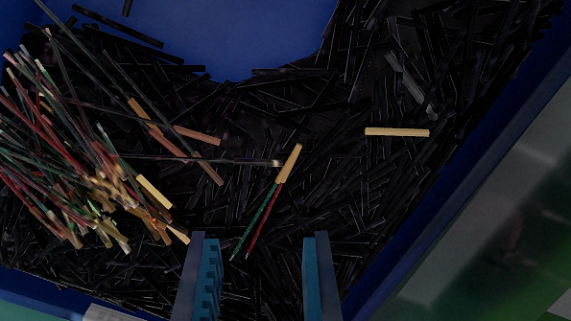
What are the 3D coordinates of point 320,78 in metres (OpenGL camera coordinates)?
(0.011, 0.027, -0.134)

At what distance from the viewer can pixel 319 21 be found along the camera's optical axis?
136 millimetres

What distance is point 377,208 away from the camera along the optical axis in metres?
0.15

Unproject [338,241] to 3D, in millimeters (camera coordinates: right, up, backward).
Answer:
(20, -31, -153)

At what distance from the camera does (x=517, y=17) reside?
0.12 metres

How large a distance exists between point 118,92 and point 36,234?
6.6 centimetres

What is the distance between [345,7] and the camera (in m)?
0.13

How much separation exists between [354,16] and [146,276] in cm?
12.2

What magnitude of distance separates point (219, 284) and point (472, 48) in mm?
101

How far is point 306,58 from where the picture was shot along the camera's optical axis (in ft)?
0.46

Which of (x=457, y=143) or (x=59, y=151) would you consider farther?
(x=457, y=143)

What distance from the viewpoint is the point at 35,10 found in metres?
0.13

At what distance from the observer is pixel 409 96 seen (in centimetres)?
12.7

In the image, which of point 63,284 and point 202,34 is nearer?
point 202,34

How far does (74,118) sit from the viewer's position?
0.12 metres

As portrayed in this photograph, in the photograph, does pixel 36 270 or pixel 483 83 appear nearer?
pixel 483 83

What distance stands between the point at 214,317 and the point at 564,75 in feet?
0.40
